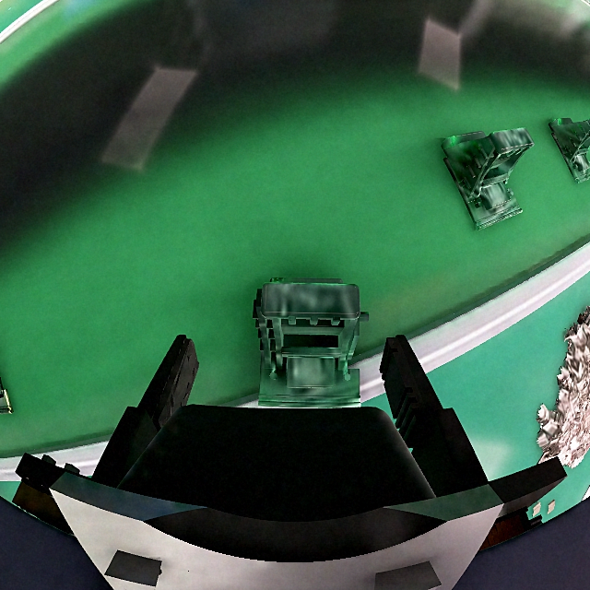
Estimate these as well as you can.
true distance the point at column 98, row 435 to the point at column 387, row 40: 0.42 metres
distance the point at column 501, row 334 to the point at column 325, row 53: 0.27 metres
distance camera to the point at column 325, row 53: 0.19 metres
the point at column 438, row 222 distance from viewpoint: 0.19 metres
